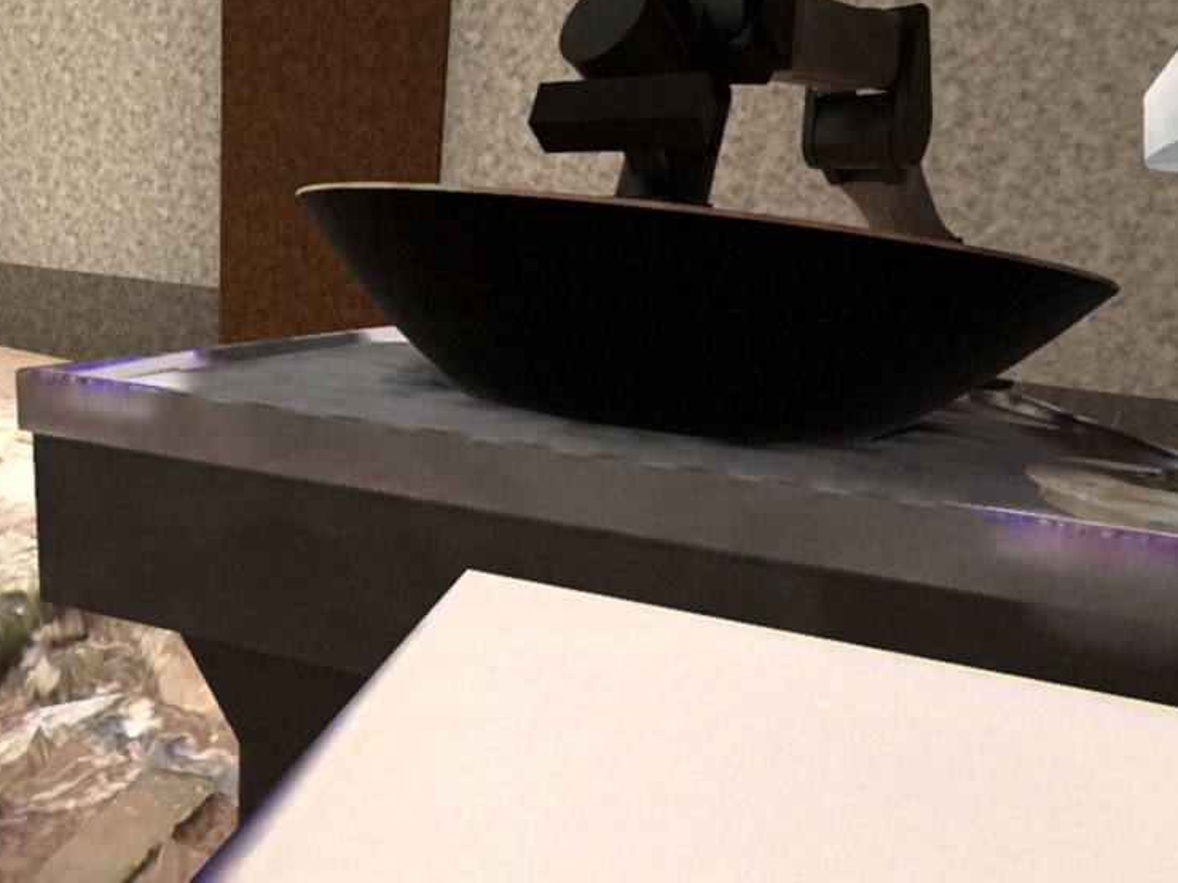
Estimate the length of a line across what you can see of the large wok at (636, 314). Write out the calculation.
Real span ≈ 36.0 cm
Edge pixels: (358, 283), (1026, 358)
Span in pixels = √((1026 - 358)² + (358 - 283)²) = 672 px
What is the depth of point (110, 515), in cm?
35.6
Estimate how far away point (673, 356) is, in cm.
34.4
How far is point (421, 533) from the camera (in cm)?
31.7
